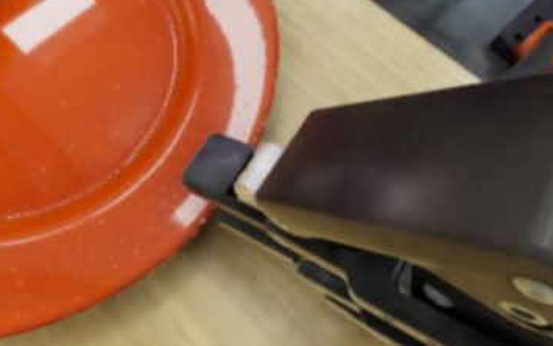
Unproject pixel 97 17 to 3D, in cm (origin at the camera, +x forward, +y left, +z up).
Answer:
(19.0, 9.6, 8.3)

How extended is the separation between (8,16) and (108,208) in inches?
4.91

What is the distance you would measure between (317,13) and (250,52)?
0.06 meters

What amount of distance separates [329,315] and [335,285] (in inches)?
2.05

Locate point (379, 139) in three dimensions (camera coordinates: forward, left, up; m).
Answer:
(0.069, -0.017, 0.006)

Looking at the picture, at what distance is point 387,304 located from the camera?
0.287 feet

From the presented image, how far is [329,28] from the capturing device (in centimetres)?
21.3

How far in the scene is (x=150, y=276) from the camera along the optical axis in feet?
0.53

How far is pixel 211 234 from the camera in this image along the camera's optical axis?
0.563 feet

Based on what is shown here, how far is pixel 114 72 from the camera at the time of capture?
183 mm

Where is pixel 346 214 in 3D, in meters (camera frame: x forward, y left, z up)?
(0.064, -0.010, -0.006)

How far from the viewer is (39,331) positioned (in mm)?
149

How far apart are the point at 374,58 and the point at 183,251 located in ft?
0.46

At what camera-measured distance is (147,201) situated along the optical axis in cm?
15.4

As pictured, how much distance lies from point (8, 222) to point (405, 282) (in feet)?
0.51

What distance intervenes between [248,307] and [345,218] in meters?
0.12

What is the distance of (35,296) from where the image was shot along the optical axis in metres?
0.13

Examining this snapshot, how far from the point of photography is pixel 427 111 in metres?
0.07
